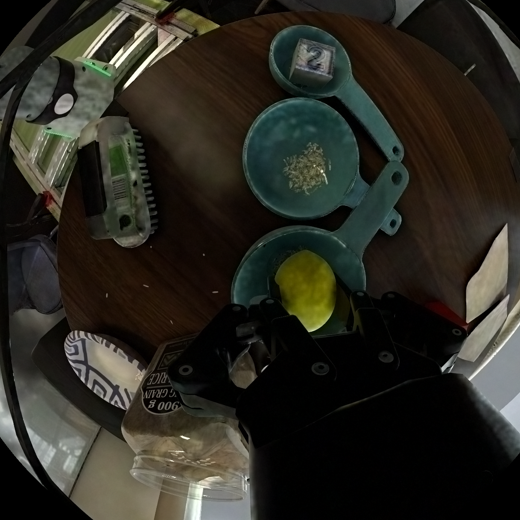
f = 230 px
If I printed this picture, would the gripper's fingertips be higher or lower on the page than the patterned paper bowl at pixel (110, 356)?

higher

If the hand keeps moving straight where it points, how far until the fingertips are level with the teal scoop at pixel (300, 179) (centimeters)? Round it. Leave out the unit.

2

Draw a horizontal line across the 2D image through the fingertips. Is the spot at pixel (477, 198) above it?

yes

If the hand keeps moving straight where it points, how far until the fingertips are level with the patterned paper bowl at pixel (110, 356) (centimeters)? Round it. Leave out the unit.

3

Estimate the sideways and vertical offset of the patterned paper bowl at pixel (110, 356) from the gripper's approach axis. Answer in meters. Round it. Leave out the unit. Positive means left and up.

[0.23, -0.13]

